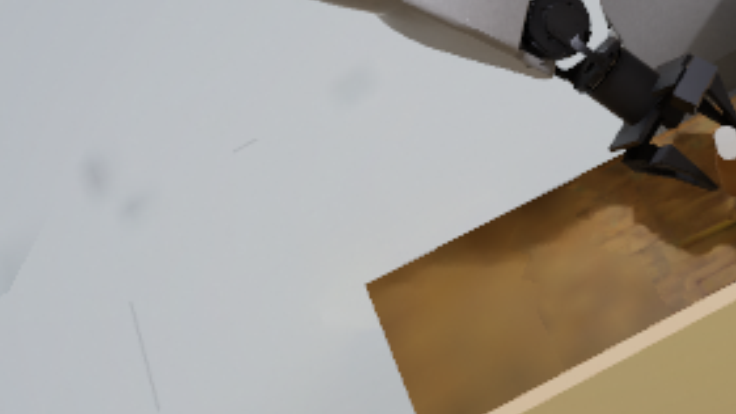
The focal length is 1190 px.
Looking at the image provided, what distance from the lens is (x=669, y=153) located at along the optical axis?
1.088m

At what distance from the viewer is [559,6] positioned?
3.523 ft

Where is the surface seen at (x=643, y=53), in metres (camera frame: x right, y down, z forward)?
(0.410, -0.229, 1.747)

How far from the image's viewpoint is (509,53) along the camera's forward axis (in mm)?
1061

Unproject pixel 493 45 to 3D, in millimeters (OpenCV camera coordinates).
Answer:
(112, -144, 1050)

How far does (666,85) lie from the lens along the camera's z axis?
105.2 centimetres

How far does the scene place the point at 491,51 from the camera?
41.95 inches

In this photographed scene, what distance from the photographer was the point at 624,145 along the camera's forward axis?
1113mm

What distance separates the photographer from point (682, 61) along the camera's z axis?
1.105m

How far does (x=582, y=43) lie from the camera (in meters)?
1.070

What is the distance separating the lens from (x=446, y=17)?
1021 millimetres

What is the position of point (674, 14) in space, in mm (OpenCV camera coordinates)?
(448, -281, 1707)
